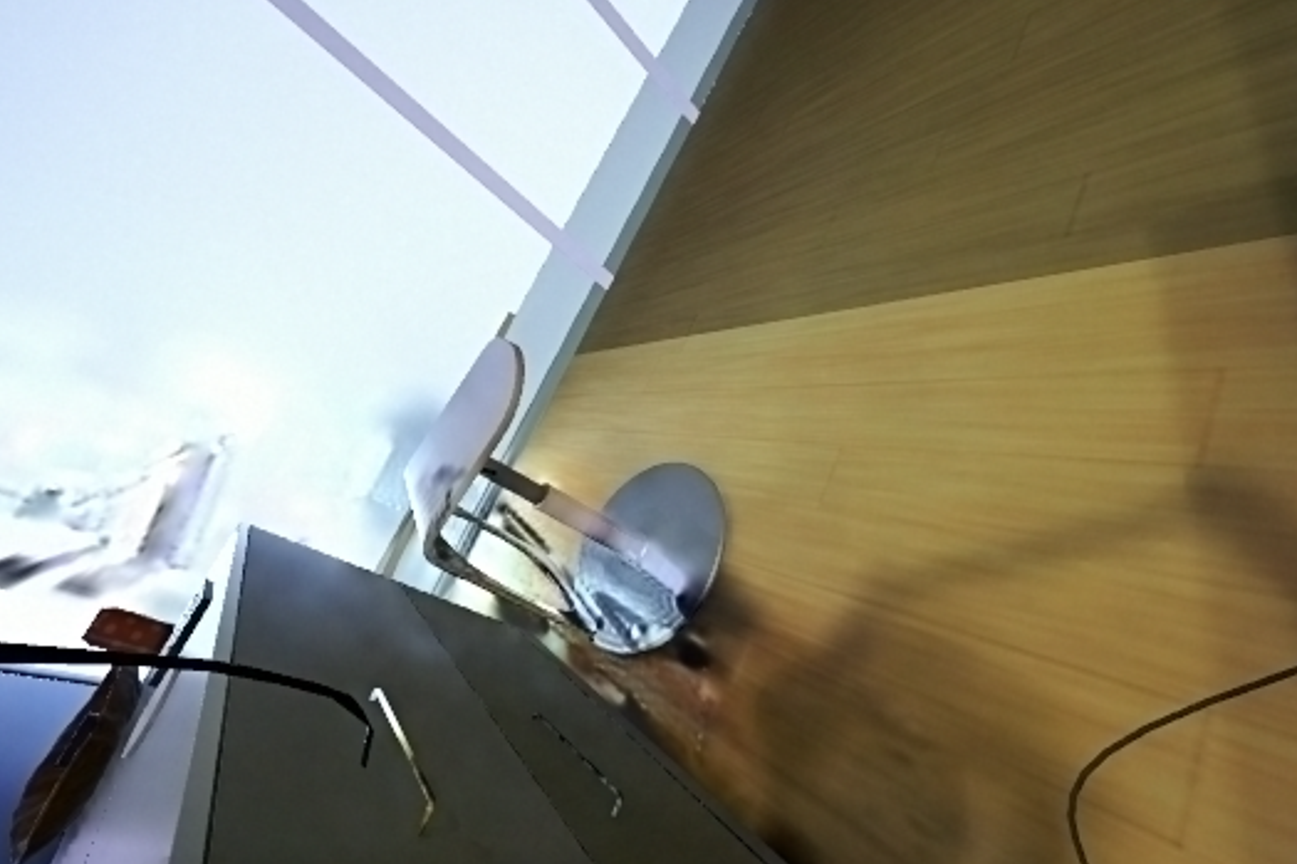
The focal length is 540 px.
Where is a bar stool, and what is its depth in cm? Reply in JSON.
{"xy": [642, 607], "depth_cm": 122.2}
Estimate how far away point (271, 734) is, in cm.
47.9
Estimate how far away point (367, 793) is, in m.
0.465
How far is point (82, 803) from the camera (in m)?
0.764
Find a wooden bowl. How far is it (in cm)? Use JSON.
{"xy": [38, 828], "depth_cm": 69.1}
